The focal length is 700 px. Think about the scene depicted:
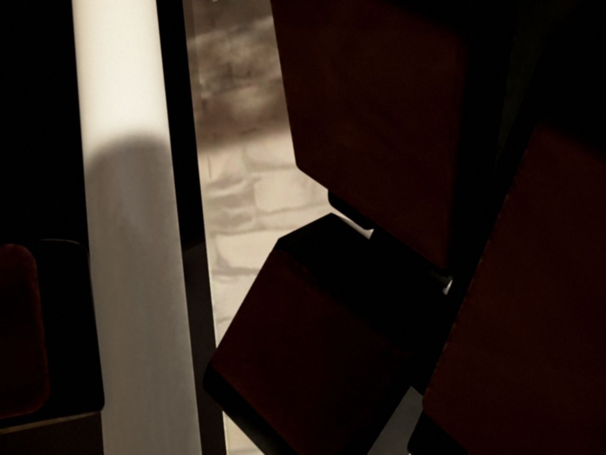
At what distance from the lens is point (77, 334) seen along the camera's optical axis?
9.5cm

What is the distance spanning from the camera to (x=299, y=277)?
0.288 feet

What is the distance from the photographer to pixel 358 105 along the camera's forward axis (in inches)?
2.62

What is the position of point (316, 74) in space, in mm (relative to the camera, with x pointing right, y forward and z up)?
(1, 69, 15)

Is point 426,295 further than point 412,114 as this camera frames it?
Yes

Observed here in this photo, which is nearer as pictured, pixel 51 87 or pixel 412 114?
pixel 412 114

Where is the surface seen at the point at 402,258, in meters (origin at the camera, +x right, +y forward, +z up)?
(0.013, 0.091, -0.004)

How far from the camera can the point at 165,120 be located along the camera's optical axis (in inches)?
4.32

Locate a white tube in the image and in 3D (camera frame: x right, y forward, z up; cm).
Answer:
(135,353), at (-2.3, 9.6, -1.7)

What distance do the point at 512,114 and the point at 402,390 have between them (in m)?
0.037

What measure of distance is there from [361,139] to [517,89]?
0.059ft

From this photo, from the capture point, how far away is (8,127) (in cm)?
69.3

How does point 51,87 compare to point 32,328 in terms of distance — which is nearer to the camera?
point 32,328

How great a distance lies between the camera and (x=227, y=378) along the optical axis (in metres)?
0.092

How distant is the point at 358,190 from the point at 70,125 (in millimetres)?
671

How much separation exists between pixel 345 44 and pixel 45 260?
0.055 metres

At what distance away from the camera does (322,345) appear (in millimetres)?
85

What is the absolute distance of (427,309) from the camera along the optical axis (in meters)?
0.086
